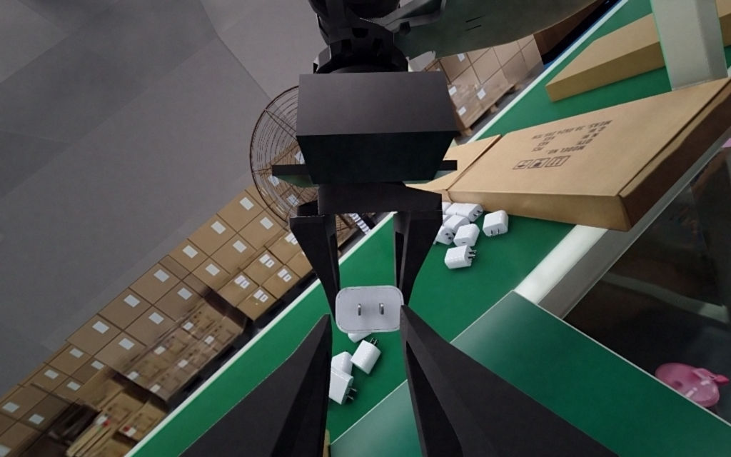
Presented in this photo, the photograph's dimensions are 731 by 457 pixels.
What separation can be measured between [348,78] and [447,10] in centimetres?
11.3

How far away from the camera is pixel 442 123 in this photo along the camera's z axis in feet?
0.212

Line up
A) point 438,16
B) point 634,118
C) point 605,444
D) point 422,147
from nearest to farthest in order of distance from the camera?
1. point 422,147
2. point 438,16
3. point 605,444
4. point 634,118

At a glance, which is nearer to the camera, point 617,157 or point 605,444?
point 605,444

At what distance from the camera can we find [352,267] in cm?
83.7

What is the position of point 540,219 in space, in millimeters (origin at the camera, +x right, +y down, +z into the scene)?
(323, -16, 452)

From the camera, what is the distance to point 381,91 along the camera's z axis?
6.9 cm

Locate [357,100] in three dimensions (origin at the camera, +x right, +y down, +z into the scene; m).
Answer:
(-0.002, -0.035, 0.067)

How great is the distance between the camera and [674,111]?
35.0cm

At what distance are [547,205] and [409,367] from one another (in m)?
0.440

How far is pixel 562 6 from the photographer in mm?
155

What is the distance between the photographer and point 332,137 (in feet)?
0.210

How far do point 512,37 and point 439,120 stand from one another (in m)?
0.177

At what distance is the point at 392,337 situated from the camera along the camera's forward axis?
46.8cm

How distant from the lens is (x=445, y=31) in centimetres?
15.2

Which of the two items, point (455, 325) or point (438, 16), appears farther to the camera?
point (455, 325)

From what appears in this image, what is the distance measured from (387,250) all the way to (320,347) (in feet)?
2.243
